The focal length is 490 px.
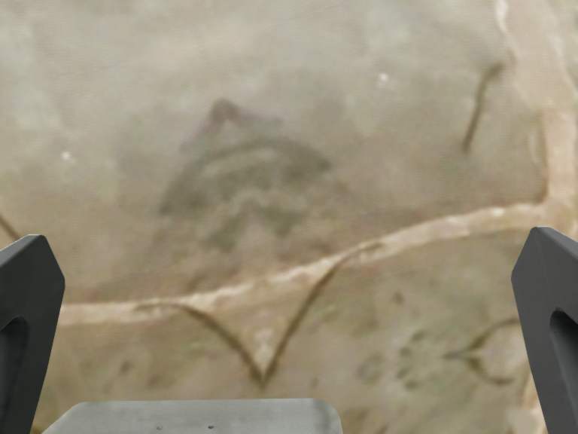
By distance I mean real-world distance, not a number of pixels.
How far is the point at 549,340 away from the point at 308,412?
780 millimetres

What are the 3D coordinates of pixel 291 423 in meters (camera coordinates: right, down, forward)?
(0.004, 0.323, 0.760)

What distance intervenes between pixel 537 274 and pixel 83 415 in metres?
0.880

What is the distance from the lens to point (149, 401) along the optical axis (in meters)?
0.862

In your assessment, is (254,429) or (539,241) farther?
(254,429)

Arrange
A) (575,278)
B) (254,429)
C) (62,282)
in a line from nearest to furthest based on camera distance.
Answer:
(575,278)
(62,282)
(254,429)

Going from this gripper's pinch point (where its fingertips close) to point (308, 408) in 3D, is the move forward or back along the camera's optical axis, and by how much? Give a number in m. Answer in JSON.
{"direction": "forward", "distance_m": 0.723}

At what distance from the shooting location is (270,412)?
80.5 cm

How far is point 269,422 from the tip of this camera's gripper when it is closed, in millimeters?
745

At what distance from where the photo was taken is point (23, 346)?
0.084 meters

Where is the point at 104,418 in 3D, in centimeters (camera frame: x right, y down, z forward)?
(-30.2, 32.9, 79.6)

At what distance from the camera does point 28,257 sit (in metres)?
0.085

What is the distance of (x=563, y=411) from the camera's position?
79 millimetres

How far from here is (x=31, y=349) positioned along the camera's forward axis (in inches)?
3.37

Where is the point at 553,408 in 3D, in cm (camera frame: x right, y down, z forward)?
(4.4, 3.2, 8.1)

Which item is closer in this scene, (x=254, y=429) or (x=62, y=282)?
(x=62, y=282)

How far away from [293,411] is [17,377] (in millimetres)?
786

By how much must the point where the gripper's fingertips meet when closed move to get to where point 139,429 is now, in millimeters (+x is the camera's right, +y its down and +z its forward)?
(-231, 321, 660)

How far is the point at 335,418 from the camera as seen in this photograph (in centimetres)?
81.4

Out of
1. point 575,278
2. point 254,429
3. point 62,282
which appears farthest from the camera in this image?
point 254,429

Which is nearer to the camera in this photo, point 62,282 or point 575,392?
point 575,392

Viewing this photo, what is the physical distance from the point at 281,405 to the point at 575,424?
31.96 inches

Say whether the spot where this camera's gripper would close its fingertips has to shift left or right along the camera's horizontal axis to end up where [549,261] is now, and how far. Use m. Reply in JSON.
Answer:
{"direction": "right", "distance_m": 0.045}

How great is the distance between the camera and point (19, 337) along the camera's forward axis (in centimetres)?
8.4

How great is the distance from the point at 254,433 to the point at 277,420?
57mm

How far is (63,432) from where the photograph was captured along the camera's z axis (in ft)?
2.449
